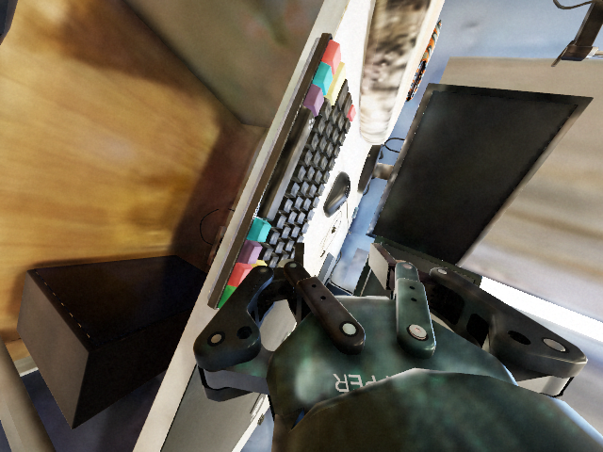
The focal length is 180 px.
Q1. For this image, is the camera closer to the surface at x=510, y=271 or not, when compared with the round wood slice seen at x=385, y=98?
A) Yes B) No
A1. B

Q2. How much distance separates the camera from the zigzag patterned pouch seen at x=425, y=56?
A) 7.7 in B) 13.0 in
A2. B

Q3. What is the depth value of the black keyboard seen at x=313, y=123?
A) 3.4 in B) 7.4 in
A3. B

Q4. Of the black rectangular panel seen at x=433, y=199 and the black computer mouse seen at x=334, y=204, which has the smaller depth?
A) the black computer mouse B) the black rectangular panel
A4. A

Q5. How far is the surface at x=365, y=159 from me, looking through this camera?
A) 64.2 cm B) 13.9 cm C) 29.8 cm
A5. A

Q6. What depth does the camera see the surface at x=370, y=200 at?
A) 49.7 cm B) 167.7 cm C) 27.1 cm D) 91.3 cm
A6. D

